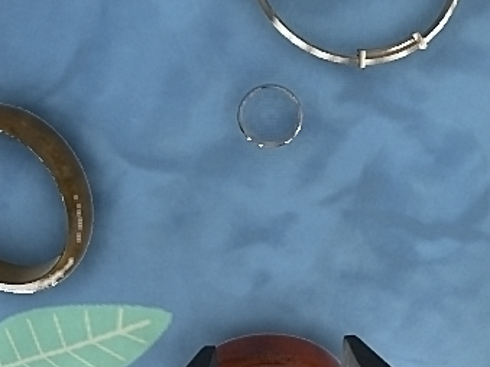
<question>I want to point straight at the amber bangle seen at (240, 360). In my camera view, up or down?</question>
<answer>Down</answer>
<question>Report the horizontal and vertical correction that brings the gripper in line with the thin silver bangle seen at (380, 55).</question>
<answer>Right 0.032 m, up 0.070 m</answer>
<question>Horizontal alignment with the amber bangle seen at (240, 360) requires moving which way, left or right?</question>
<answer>Left</answer>
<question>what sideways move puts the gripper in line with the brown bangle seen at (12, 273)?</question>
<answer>Left 0.102 m</answer>
